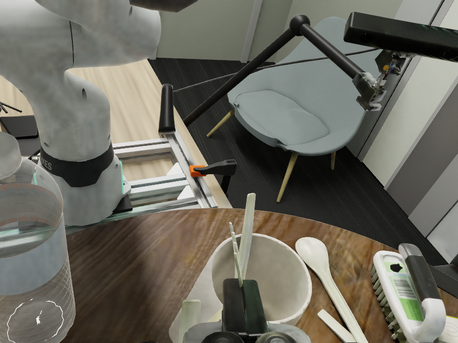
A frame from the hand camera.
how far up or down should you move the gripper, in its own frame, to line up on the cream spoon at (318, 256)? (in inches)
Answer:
Down: 3.8 inches.
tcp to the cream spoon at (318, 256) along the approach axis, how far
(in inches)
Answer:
10.6 inches.
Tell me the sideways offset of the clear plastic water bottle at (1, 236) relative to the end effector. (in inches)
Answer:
Left: 5.0 inches.
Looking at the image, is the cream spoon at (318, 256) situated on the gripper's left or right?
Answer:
Right.
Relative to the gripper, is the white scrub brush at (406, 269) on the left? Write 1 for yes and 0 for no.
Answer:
0
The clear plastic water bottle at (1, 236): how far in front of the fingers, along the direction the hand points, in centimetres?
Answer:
6.4 centimetres.
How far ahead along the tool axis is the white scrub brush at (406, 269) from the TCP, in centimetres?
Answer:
25.3 centimetres.
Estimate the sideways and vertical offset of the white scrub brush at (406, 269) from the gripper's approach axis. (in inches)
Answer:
Right: 7.8 inches, down: 4.1 inches.
